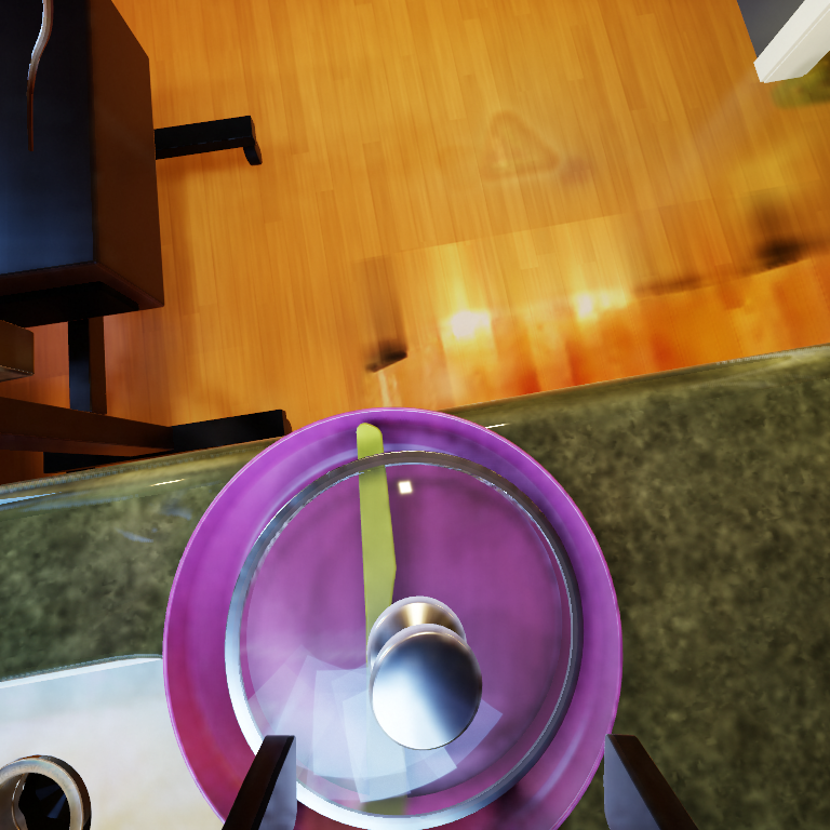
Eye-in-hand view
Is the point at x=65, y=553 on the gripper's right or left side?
Left.

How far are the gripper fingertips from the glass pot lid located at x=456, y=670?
1.8 cm.

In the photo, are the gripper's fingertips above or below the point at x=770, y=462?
Below.

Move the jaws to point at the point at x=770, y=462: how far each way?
Right by 16.3 cm / up by 6.2 cm.

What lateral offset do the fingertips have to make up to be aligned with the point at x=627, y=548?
Right by 9.2 cm.

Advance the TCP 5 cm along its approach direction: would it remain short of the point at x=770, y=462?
Yes.

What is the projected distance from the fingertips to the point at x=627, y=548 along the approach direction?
7.9 cm.

